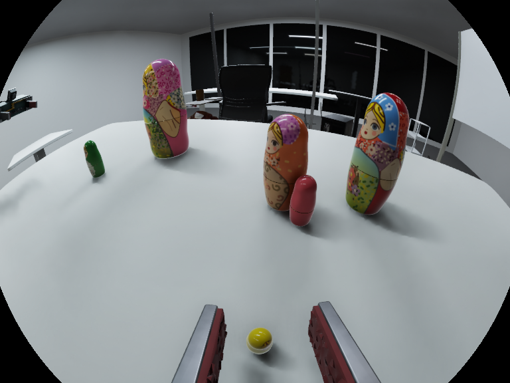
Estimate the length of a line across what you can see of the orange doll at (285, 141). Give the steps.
Real span ≈ 5.9 cm
Edges: (285, 183), (286, 113)
Span in the image = √((286 − 285)² + (183 − 113)²) = 70 px
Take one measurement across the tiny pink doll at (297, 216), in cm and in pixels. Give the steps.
Real span ≈ 1.9 cm
Edges: (289, 215), (310, 218)
Span in the image = √((310 − 289)² + (218 − 215)²) = 21 px
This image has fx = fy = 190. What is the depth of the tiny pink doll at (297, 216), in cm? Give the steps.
Depth = focal length × real span ÷ span in the image = 190 × 1.9 ÷ 21 = 17.2 cm
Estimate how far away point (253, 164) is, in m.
0.27
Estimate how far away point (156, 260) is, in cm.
13.2
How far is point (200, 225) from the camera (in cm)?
16.9
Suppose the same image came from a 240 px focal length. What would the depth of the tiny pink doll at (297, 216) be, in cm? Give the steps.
Depth = focal length × real span ÷ span in the image = 240 × 1.9 ÷ 21 = 21.7 cm
